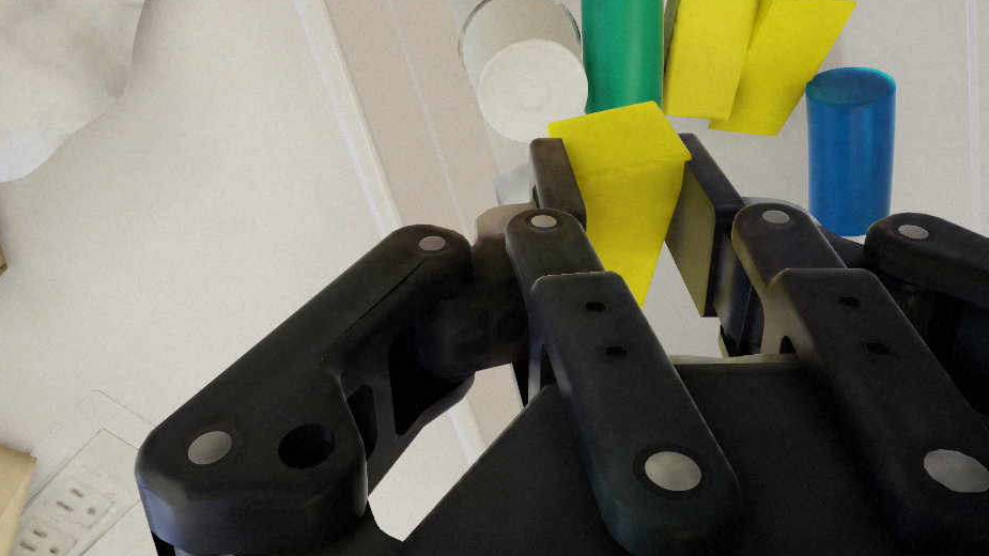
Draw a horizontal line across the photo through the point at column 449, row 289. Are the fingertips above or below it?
above

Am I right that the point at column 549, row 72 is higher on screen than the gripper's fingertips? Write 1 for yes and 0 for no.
1

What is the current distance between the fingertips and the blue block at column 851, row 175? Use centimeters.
17.3

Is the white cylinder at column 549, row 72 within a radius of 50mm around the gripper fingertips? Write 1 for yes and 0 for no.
0

